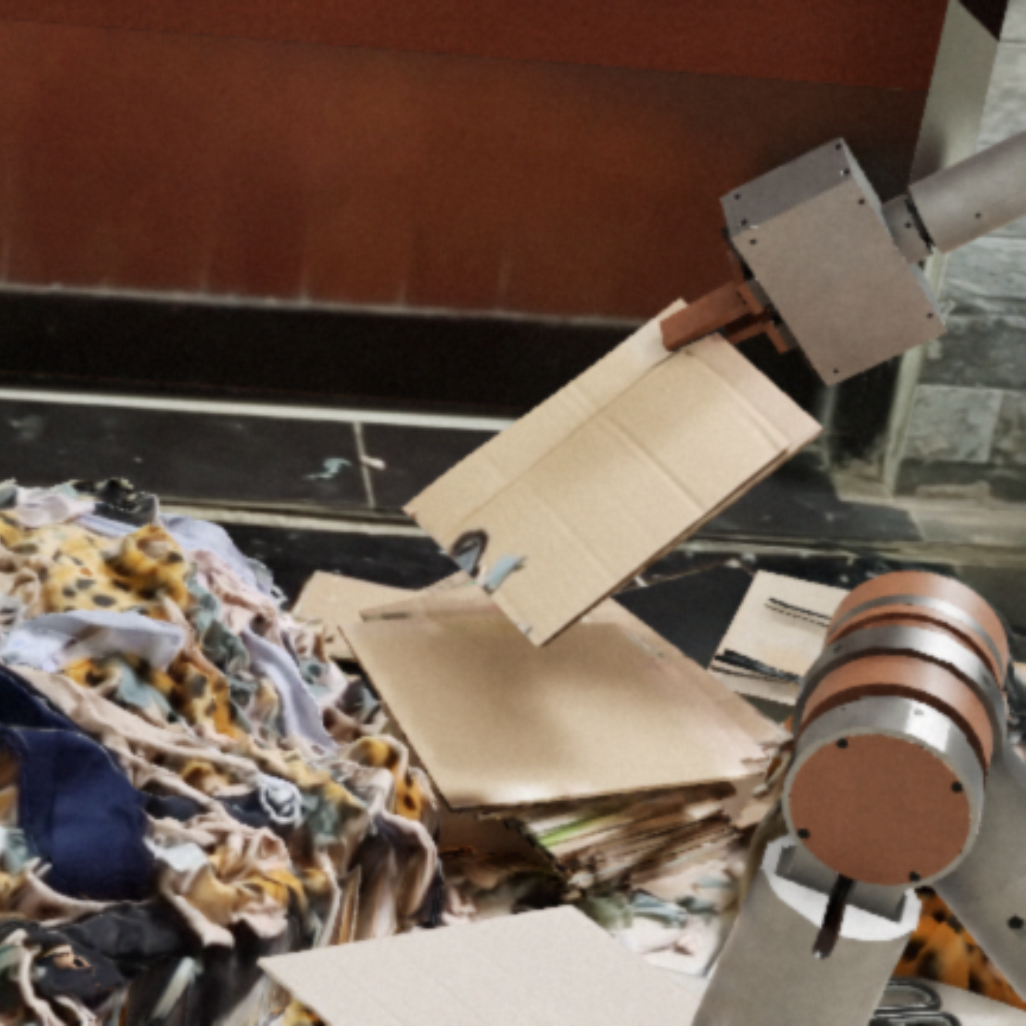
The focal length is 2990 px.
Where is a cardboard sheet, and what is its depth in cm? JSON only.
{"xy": [668, 440], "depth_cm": 185.9}
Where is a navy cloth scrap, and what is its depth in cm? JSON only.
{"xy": [74, 773], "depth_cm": 166.6}
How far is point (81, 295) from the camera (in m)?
2.415
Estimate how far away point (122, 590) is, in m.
1.793
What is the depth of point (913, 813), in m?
0.862
